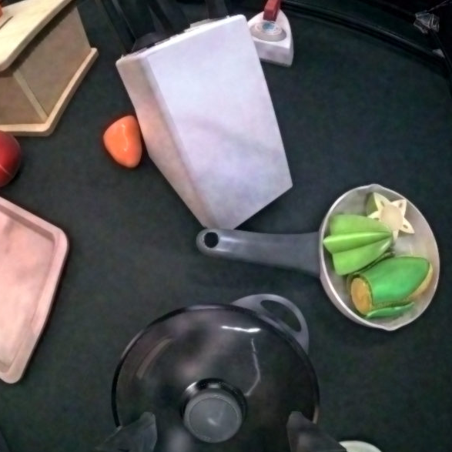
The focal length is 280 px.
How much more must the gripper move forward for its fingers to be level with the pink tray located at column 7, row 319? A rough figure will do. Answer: 3 inches.
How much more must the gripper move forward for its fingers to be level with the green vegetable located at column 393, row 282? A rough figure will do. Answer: 3 inches.
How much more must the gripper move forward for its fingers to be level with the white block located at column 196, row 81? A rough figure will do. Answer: 3 inches.
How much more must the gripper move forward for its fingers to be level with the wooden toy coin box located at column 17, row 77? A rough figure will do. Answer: 6 inches.
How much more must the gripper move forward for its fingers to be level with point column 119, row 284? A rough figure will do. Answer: 5 inches.
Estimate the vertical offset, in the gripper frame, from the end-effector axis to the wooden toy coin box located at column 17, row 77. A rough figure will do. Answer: 7 inches up.
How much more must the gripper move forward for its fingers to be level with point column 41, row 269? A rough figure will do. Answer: 5 inches.
